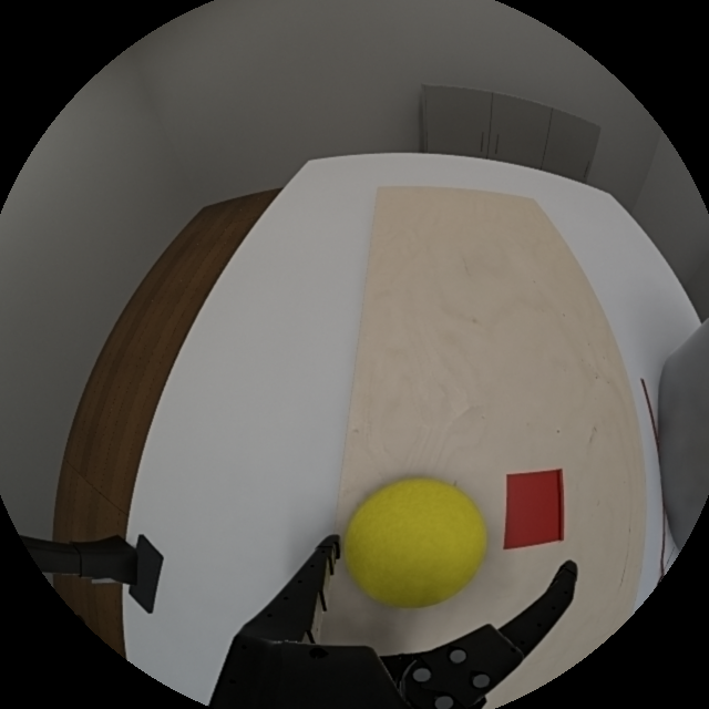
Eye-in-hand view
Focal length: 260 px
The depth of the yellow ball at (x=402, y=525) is 10.3 cm.
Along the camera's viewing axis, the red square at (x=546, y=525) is 10.8 cm out.
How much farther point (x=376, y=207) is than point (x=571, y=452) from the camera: 16.7 cm.
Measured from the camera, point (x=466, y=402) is 16.0 cm away.
